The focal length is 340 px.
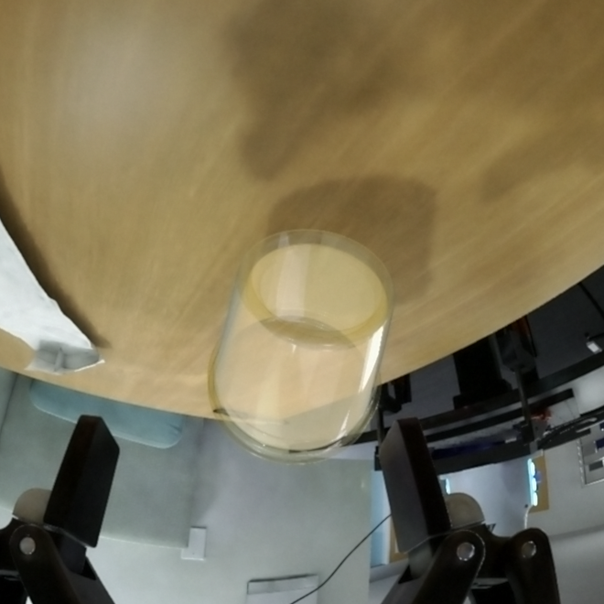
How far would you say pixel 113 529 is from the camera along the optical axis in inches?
29.15

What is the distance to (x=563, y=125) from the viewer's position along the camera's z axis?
0.096 meters

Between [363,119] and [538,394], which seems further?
[538,394]

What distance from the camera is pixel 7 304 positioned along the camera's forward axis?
17.3 cm

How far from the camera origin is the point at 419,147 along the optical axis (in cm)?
11.0

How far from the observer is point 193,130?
99 millimetres

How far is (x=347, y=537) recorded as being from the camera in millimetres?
1230

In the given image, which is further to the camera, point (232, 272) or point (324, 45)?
point (232, 272)

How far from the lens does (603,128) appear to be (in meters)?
0.093

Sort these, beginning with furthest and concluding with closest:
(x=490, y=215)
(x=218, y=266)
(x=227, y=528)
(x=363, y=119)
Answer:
(x=227, y=528), (x=218, y=266), (x=490, y=215), (x=363, y=119)

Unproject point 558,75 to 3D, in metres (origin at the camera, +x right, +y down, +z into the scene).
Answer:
(0.096, -0.076, 0.078)

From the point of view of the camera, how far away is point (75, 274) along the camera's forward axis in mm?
166

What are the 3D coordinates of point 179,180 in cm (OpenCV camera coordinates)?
(-4.6, -4.6, 11.8)

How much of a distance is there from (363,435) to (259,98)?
0.464 m

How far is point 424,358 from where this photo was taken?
303 mm

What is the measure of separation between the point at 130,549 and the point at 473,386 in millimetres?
1084

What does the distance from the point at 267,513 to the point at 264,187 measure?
4.281 feet

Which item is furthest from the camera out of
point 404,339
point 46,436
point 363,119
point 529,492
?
point 46,436

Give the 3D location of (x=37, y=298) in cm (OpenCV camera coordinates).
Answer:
(-16.9, 0.2, 17.2)

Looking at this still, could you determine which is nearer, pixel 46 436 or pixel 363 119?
pixel 363 119

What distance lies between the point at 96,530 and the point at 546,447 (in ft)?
3.962

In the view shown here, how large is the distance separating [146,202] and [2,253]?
101mm

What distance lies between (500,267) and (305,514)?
1.335m
